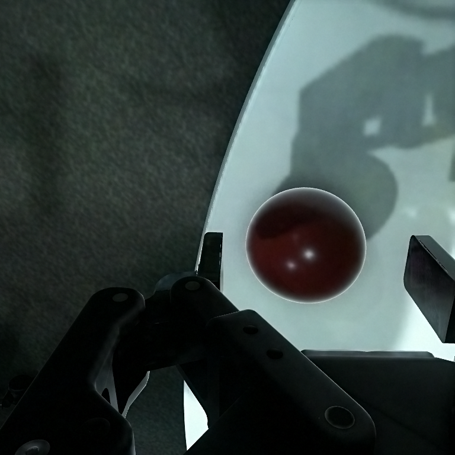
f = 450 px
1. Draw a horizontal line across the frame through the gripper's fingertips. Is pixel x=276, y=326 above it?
no
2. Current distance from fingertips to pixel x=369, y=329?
0.102 m
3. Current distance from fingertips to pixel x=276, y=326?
0.091 m
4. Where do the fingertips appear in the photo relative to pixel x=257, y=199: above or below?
below
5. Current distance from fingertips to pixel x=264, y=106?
0.075 m
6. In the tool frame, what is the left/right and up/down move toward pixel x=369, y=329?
right 0.046 m, down 0.074 m
